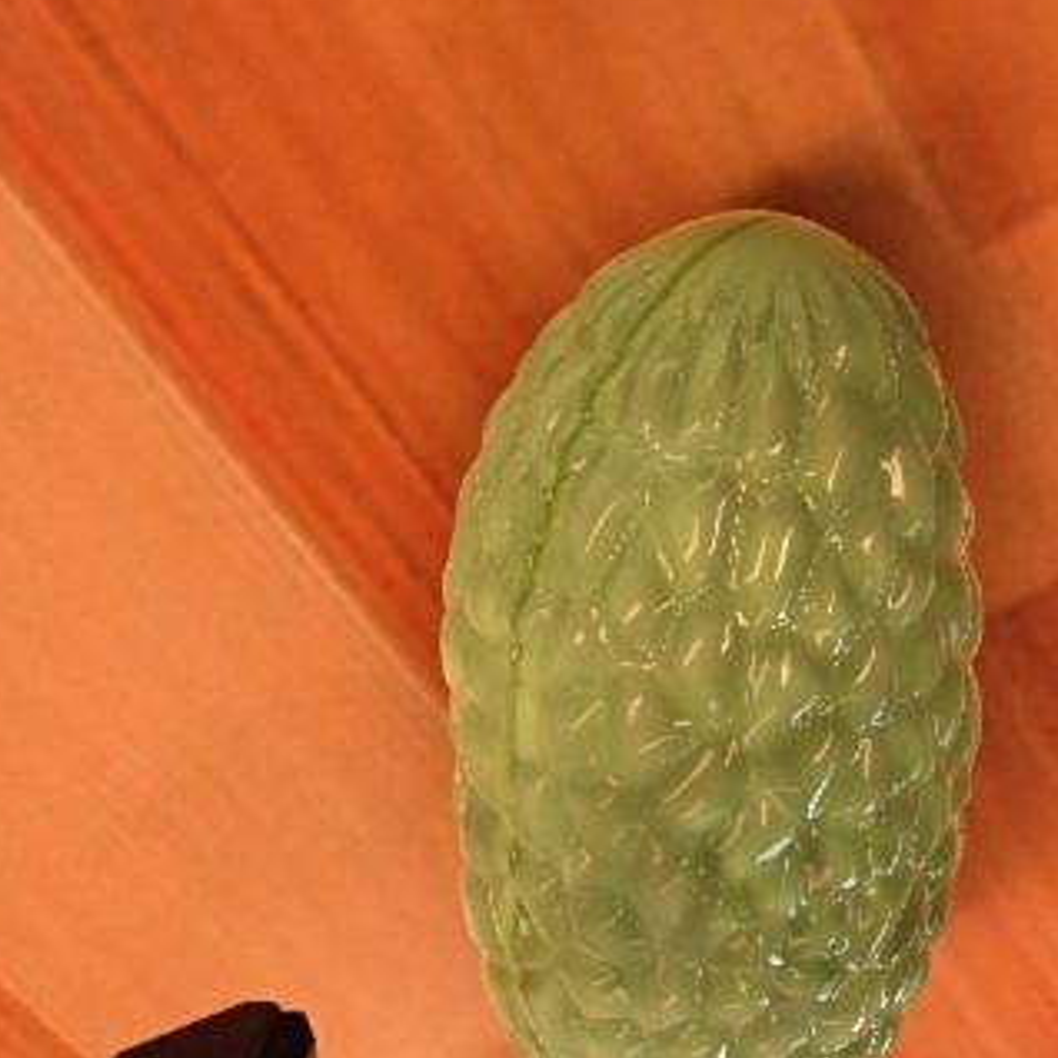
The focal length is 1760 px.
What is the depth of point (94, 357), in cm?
14.5
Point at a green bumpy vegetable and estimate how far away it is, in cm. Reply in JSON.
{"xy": [766, 420], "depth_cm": 11.1}
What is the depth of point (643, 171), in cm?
13.7
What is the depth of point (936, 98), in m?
0.133
